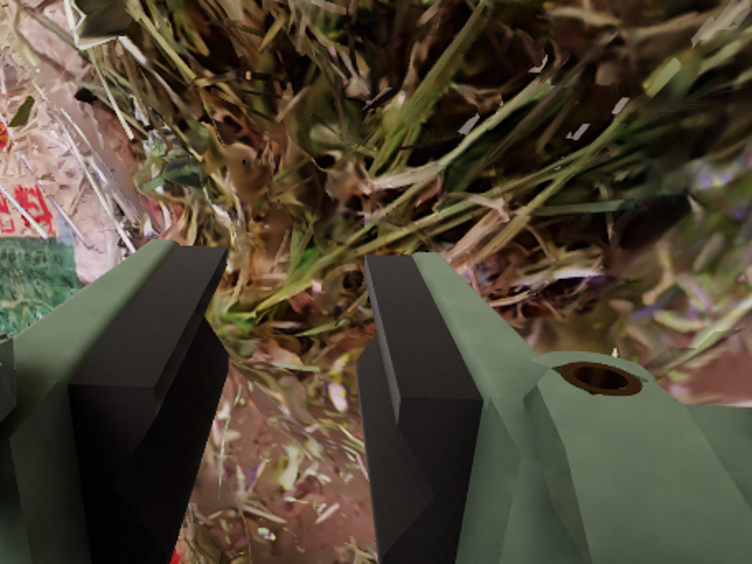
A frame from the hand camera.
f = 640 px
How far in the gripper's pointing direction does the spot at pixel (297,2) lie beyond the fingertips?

29.4 cm

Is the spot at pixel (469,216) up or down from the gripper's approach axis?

down

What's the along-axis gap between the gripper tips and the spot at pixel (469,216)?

31.9 cm

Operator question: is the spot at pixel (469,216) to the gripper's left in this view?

no

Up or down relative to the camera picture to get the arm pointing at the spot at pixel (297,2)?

up

